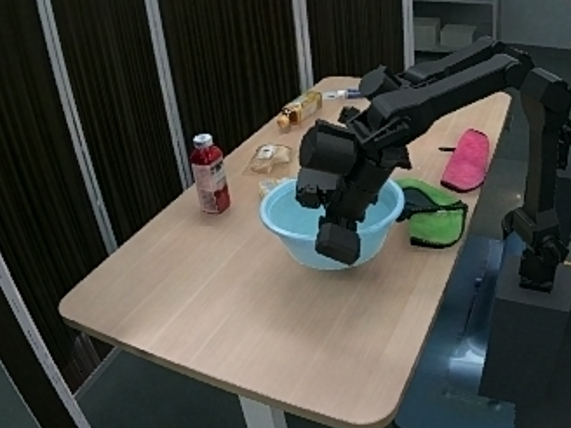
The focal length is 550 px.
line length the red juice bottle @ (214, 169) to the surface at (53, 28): 62 cm
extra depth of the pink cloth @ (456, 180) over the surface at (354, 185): 50 cm
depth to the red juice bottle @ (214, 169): 122 cm
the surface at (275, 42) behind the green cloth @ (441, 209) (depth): 91 cm
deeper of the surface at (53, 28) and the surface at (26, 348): the surface at (53, 28)
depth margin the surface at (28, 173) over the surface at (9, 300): 56 cm
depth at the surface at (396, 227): 115 cm
